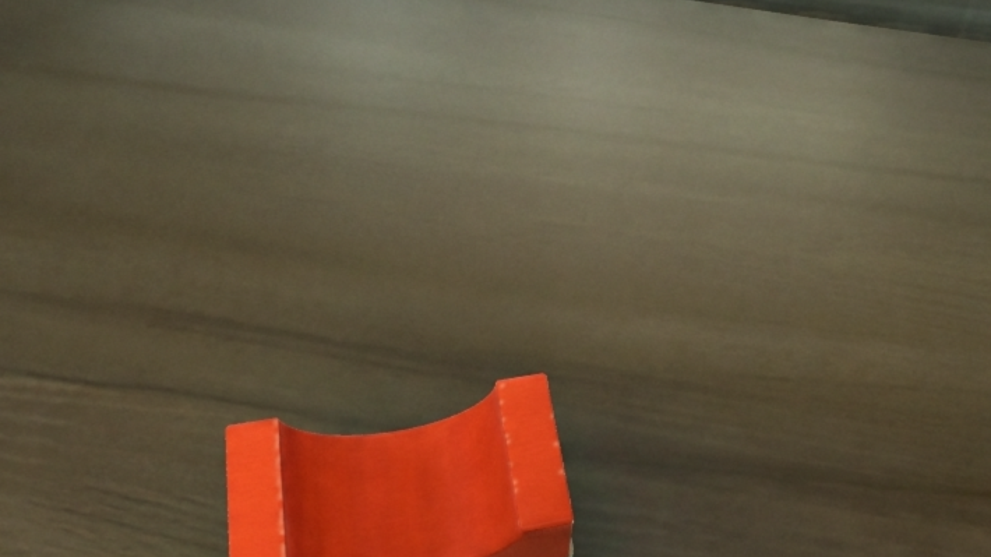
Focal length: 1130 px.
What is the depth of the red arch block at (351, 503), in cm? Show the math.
Actual size ≈ 5.9 cm
Edge pixels: (229, 524), (563, 468)
Size in the image = √((563 − 229)² + (524 − 468)²) = 339 px
Distance = focal length × actual size ÷ size in the image = 1130 × 5.9 ÷ 339 = 19.7 cm
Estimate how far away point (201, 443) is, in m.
0.295
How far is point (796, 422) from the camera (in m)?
0.306
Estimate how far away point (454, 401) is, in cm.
30.4
